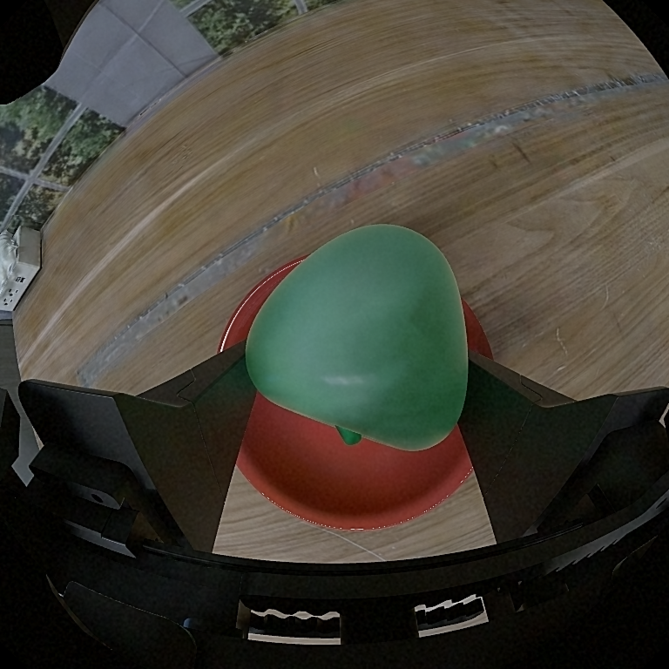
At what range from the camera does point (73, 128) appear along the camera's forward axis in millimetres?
224

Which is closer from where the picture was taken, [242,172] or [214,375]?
[214,375]

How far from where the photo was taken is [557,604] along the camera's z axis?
0.015 metres

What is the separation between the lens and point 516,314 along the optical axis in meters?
0.192

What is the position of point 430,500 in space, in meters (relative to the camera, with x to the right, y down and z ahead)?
(0.053, 0.091, 0.150)

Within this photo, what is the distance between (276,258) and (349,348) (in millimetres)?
182

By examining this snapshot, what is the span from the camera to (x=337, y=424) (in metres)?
0.073

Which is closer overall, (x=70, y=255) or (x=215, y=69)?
(x=215, y=69)

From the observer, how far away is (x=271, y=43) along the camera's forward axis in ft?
0.796

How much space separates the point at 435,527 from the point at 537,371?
13.8 centimetres

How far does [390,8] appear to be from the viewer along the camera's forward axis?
0.704 feet

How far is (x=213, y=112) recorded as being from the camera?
0.251m

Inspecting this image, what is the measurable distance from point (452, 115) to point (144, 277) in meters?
0.314

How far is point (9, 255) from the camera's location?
259 millimetres

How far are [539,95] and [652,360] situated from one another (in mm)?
254

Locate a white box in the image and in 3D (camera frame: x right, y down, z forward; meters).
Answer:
(16,292), at (-0.502, -0.067, 0.306)

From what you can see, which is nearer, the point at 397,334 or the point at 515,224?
the point at 397,334

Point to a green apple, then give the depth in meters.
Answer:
(355, 306), 0.069 meters

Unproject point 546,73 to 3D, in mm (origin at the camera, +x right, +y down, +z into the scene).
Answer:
(210, -259, 181)
